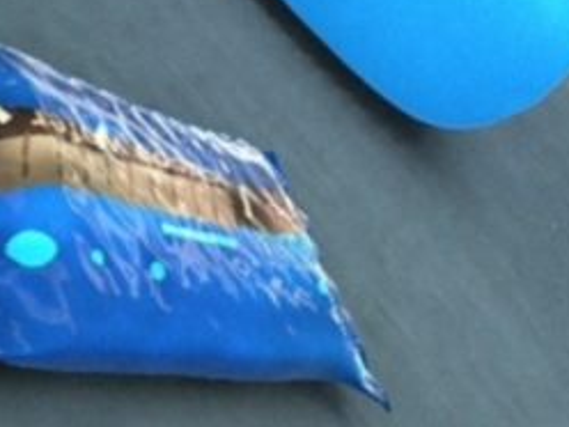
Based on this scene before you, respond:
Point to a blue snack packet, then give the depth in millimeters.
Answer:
(154, 265), 202 millimeters

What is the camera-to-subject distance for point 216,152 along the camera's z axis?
0.783 ft

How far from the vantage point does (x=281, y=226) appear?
24.1 cm

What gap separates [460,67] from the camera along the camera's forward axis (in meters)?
0.34

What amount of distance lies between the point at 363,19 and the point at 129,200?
0.15 m

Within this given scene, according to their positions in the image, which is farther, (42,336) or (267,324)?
(267,324)

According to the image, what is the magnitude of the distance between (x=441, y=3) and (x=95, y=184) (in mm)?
158

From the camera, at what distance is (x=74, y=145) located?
201 millimetres

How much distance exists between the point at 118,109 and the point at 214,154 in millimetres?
25

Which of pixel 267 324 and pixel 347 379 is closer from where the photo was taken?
pixel 267 324

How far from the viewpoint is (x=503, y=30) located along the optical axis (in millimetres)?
334

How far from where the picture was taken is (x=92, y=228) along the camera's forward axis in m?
0.19

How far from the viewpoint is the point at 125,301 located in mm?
192

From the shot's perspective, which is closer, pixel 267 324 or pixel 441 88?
pixel 267 324

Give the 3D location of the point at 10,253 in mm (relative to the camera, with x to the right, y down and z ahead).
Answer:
(-42, 6, 183)

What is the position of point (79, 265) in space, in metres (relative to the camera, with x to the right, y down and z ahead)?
(-0.032, 0.008, 0.186)

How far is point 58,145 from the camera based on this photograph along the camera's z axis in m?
0.20
